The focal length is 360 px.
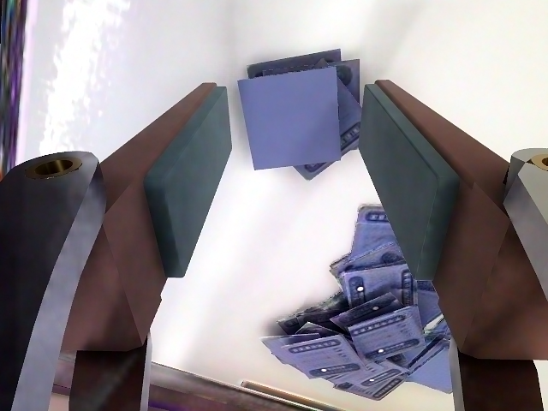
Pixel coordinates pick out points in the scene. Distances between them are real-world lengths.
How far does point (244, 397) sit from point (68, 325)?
205 millimetres

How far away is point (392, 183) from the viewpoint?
2.83 inches

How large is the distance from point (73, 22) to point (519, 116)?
0.158 meters

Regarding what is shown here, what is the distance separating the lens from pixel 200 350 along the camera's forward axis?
20.3 cm

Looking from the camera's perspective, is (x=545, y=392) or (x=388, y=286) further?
(x=545, y=392)

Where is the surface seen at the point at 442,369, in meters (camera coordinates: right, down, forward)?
(0.092, 0.089, 0.194)

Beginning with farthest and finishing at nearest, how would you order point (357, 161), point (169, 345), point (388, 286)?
point (169, 345)
point (388, 286)
point (357, 161)

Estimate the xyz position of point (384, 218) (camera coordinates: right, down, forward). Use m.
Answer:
(0.047, 0.006, 0.151)

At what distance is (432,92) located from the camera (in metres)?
0.125

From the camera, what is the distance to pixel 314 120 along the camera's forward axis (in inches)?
4.77

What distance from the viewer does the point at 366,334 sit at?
16.4 centimetres

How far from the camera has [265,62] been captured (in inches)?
4.72

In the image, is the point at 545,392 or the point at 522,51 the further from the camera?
the point at 545,392

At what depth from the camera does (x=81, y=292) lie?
0.045 meters

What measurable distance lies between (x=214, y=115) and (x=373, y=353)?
0.465 ft

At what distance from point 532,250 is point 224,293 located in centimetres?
16.0

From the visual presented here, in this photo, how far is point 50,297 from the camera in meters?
0.025
